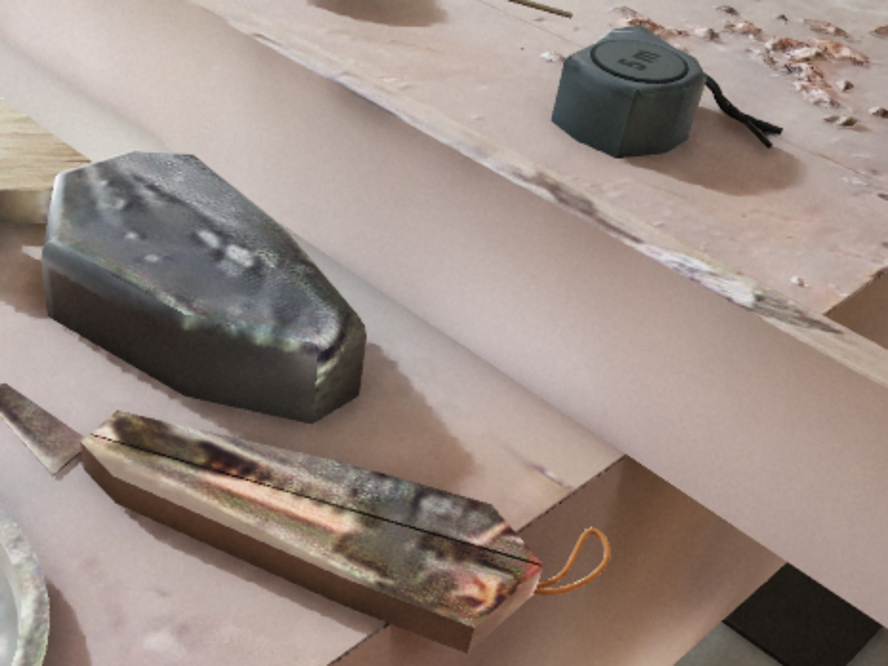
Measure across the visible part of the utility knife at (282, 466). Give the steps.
Real size ≈ 15.5 cm
Edge pixels: (109, 416), (519, 536)
Apparent size = √((519 - 109)² + (536 - 416)²) = 427 px
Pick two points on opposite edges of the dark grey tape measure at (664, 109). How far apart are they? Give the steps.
Real size ≈ 6.5 cm
Edge pixels: (636, 156), (696, 57)
Apparent size = √((696 - 636)² + (156 - 57)²) = 116 px
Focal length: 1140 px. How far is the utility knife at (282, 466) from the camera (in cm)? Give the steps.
Depth = focal length · real size / apparent size = 1140 · 15.5 / 427 = 41.4 cm
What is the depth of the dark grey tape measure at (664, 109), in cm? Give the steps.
Depth = focal length · real size / apparent size = 1140 · 6.5 / 116 = 63.9 cm
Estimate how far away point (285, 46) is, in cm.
50.6
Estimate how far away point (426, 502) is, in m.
0.403
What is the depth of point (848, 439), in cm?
37.3
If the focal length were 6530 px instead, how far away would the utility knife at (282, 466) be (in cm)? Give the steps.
Depth = focal length · real size / apparent size = 6530 · 15.5 / 427 = 237.0 cm
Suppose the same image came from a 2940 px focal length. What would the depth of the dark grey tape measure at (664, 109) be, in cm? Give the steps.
Depth = focal length · real size / apparent size = 2940 · 6.5 / 116 = 164.7 cm
